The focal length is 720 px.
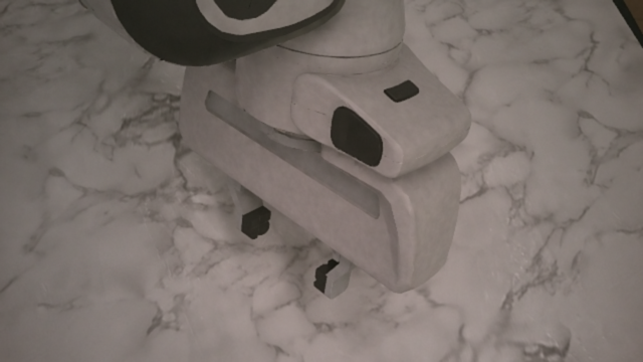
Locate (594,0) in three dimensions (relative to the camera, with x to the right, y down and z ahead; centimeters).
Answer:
(28.2, -18.6, 74.3)

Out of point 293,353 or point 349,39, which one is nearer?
point 349,39

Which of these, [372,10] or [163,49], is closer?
[163,49]

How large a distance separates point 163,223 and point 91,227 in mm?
59

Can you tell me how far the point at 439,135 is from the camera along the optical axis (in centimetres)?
35.2

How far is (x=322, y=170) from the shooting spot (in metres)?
0.401

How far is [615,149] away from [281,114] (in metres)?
0.407

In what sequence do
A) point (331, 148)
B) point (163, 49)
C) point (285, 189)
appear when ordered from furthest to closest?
point (285, 189) → point (331, 148) → point (163, 49)

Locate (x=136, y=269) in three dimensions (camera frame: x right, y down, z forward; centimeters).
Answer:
(-15.1, 7.2, 58.7)

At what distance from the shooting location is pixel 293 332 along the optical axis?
565 millimetres

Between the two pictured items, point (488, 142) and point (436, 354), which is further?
point (488, 142)

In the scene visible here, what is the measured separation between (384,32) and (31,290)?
1.245 feet

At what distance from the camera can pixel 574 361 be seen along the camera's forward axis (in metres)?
0.560

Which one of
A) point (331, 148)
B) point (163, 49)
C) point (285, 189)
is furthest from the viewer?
point (285, 189)

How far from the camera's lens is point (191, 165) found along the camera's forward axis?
63.5 cm

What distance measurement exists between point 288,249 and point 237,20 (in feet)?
1.124

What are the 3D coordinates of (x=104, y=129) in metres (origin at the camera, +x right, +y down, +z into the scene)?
(-0.196, -0.047, 0.651)

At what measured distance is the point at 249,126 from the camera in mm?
432

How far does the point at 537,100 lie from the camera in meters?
0.680

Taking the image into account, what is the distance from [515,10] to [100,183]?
1.448 ft

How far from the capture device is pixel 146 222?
0.607 m

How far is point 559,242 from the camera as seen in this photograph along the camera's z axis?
1.997 ft

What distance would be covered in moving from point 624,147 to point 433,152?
377 mm
